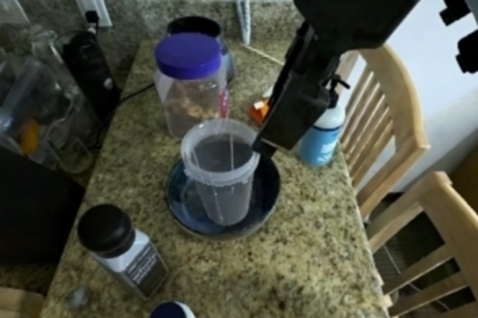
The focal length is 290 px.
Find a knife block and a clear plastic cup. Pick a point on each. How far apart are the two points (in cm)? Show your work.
Knife block: at (4, 191), depth ≈ 46.3 cm
Clear plastic cup: at (226, 169), depth ≈ 49.3 cm
Gap across the image ≈ 34.7 cm
Depth gap = 49.3 - 46.3 = 3.0 cm
Straight-line distance = √(gap across the image² + depth gap²) = √(34.7² + 3.0²) = 34.8 cm
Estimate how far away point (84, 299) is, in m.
0.41
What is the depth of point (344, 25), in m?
0.17
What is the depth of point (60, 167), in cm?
69.2
